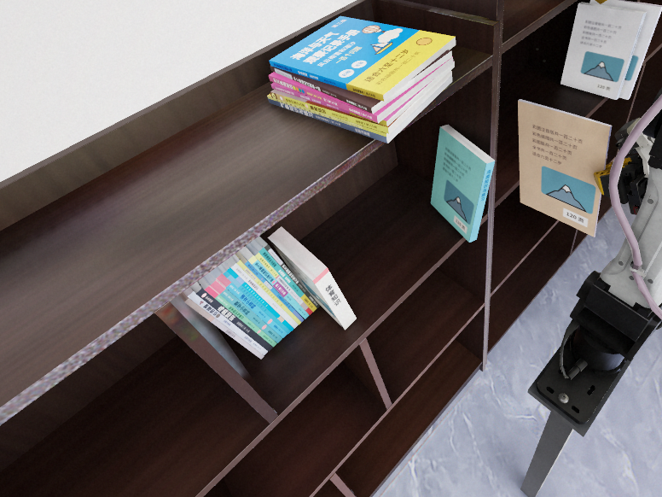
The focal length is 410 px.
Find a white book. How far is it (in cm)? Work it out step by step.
Location: (611, 41)
Edges: (588, 92), (612, 6)
Size in pixels = √((612 - 588)² + (92 - 6)²) = 89 px
Real size ≈ 22.8 cm
Depth = focal length · real size / size in pixels = 410 · 22.8 / 89 = 105.0 cm
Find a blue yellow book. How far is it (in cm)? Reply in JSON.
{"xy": [338, 45], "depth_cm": 63.7}
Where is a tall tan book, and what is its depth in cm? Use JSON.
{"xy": [568, 182], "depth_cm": 77.8}
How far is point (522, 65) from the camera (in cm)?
132.5
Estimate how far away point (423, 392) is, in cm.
142.0
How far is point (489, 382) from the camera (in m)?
1.49
